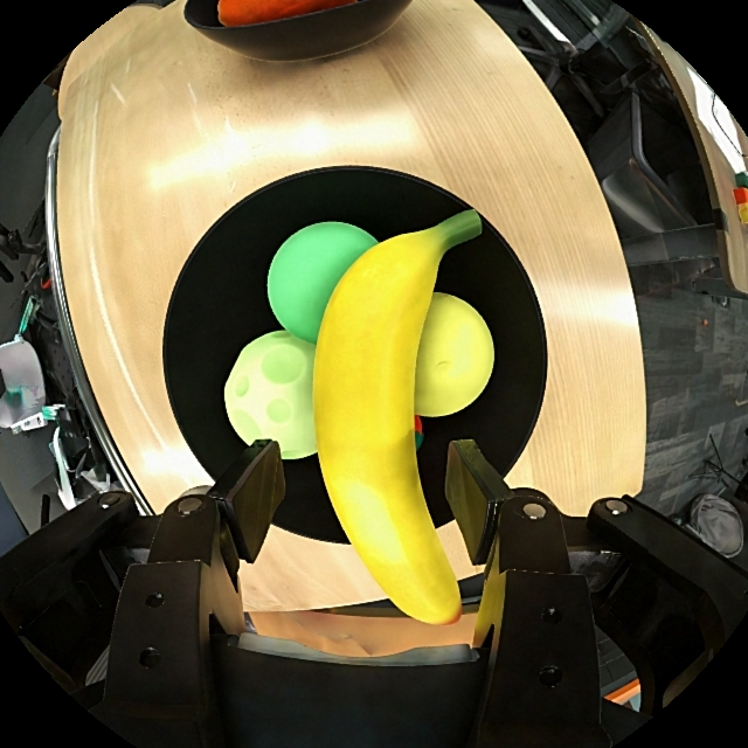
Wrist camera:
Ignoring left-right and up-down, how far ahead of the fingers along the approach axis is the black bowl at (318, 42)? 5.0 cm
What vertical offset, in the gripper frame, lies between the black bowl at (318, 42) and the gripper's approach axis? up by 22.6 cm
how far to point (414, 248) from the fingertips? 7.2 cm
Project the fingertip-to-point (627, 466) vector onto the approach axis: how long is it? 8.3 cm
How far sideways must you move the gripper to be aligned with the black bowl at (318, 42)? left by 3.1 cm
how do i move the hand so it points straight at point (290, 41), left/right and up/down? left by 4.7 cm, up by 22.1 cm
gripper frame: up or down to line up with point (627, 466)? down
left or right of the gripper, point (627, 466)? right
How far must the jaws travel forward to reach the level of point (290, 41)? 4.2 cm
